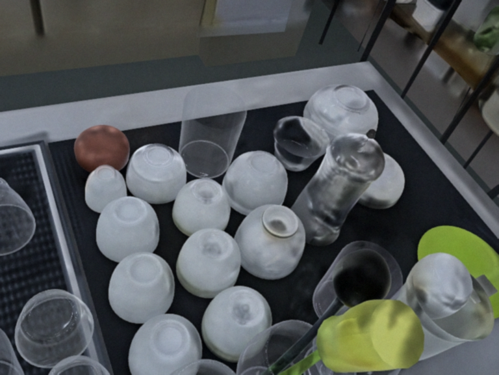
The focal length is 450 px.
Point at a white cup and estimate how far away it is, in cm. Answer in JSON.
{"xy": [208, 253], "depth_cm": 50.3}
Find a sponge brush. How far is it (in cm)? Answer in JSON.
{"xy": [345, 340], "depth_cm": 31.7}
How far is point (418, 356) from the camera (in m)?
0.306
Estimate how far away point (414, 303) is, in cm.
47.2
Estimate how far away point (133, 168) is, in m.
0.582
